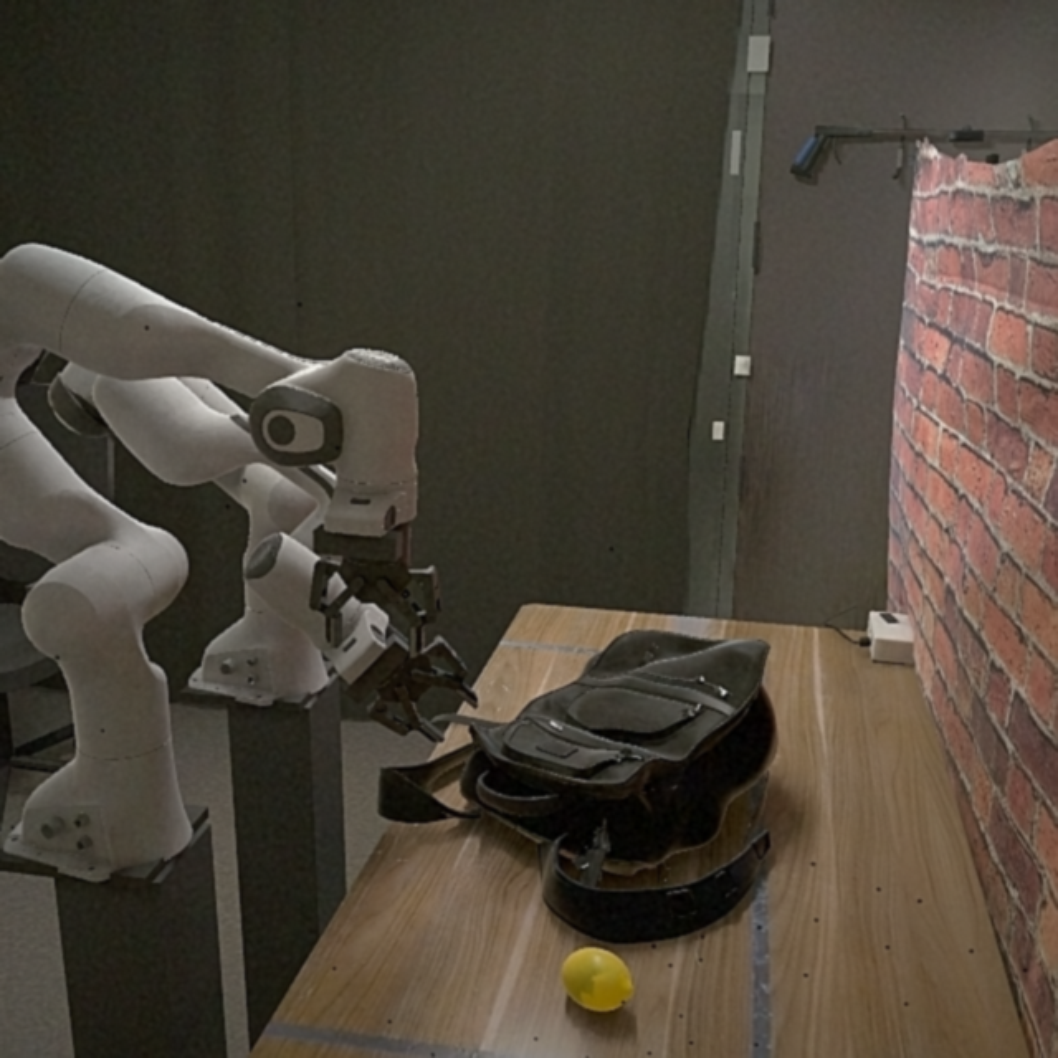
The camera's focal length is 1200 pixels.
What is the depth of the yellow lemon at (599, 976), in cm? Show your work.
True size ≈ 6.0 cm
Edges: (575, 1000), (618, 958)
Size in pixels = √((618 - 575)² + (1000 - 958)²) = 60 px
Distance = focal length · true size / size in pixels = 1200 · 6.0 / 60 = 120.0 cm
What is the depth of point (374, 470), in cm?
126.6
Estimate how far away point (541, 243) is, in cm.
327.3
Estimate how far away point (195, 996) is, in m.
1.555
